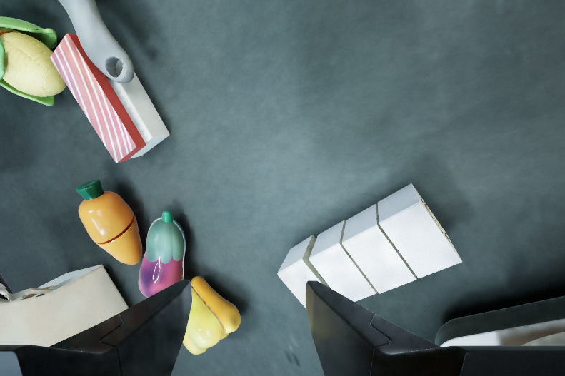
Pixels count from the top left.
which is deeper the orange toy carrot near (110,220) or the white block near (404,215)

The orange toy carrot

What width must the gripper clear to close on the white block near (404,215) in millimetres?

About 25 mm

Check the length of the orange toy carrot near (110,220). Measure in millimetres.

About 50 mm

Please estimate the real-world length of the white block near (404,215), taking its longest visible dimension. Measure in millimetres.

About 49 mm

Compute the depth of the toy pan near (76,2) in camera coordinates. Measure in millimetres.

About 161 mm

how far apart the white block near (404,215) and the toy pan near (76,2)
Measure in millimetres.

About 219 mm

